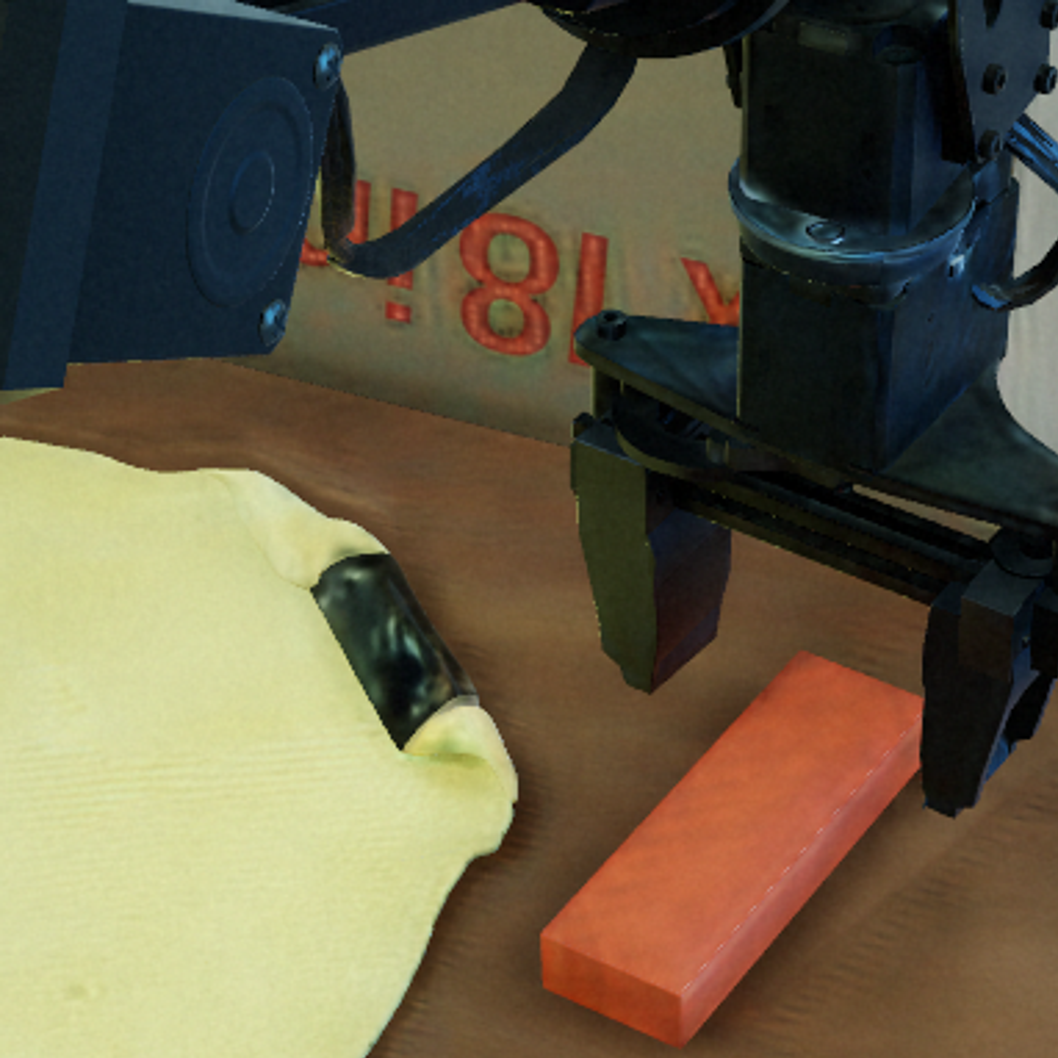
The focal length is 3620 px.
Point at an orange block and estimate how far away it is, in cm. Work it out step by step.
Location: (746, 835)
Opposite edges: (670, 790), (802, 902)
Span in pixels = √((802 − 670)² + (902 − 790)²) = 173 px
Physical span ≈ 3.1 cm
Distance from the camera = focal length × physical span / span in pixels = 3620 × 3.1 / 173 = 64.9 cm
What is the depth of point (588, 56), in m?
0.524
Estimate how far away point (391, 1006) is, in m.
0.609
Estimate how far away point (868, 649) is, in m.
0.689
